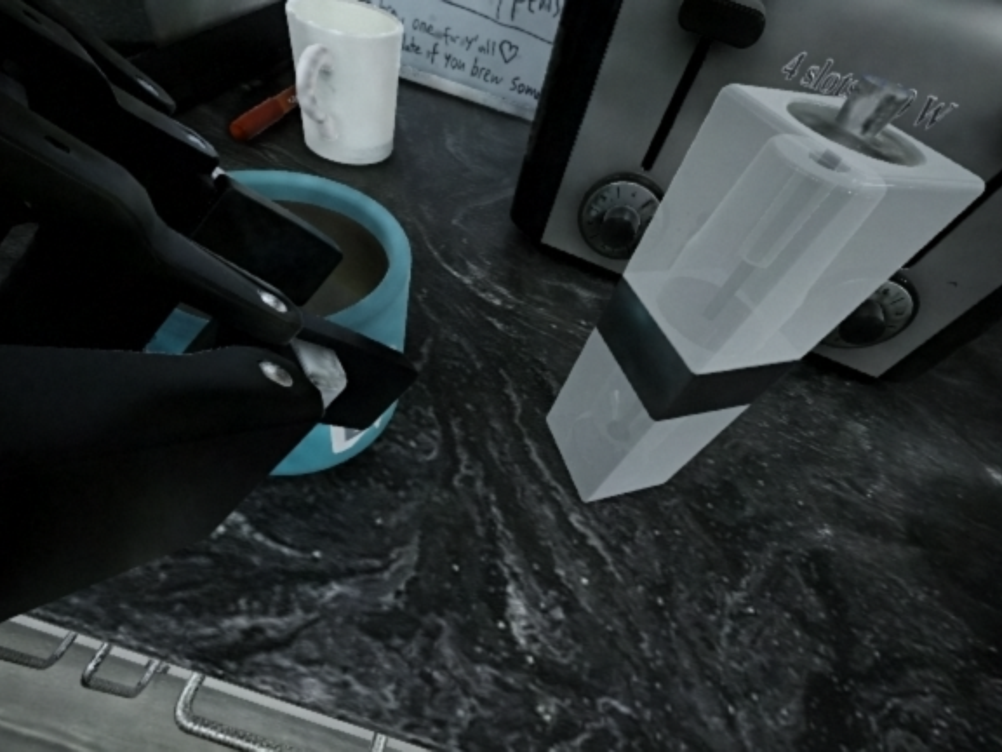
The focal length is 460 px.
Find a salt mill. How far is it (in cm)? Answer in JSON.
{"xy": [755, 201], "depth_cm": 10.8}
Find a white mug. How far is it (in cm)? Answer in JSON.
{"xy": [336, 75], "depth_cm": 29.1}
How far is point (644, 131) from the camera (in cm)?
23.6
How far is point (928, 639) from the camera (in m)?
0.194
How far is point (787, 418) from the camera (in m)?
0.262
